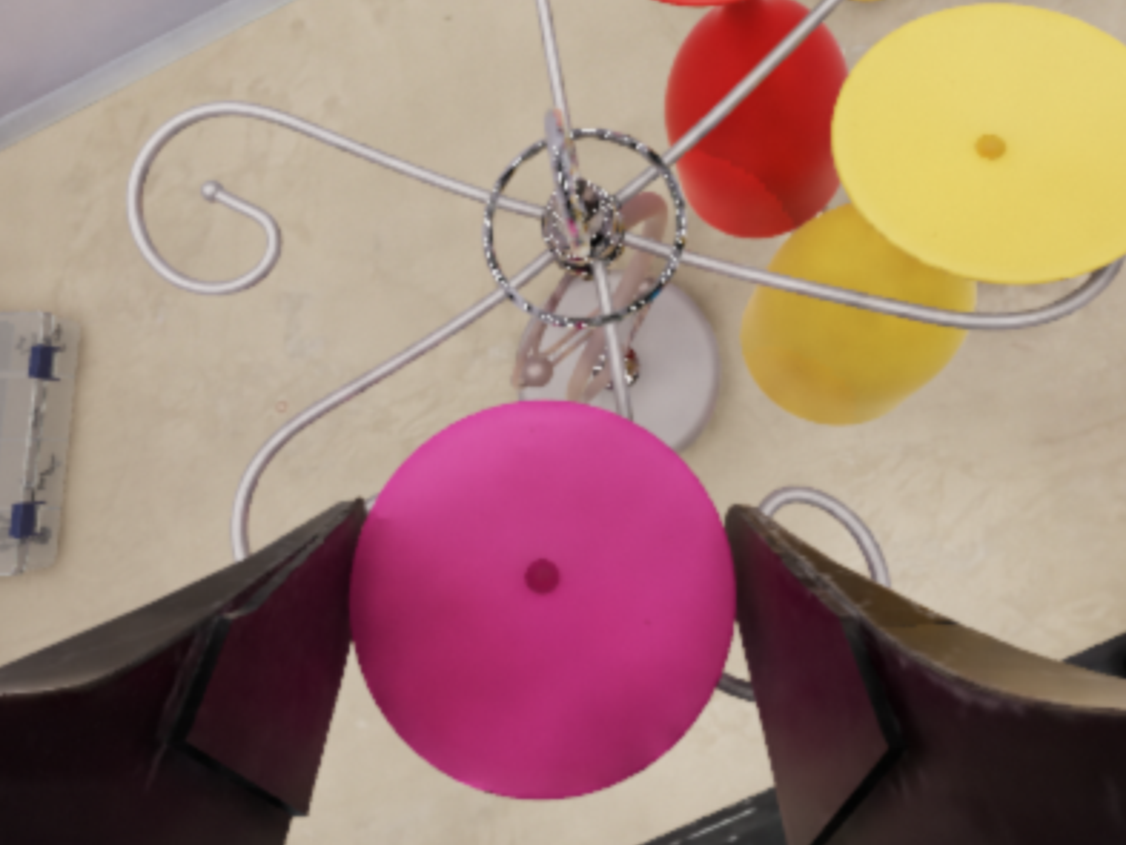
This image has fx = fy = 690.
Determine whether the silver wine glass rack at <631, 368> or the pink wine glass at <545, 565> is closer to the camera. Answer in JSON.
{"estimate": "pink wine glass"}
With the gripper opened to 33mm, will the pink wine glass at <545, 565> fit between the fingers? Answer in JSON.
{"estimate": false}
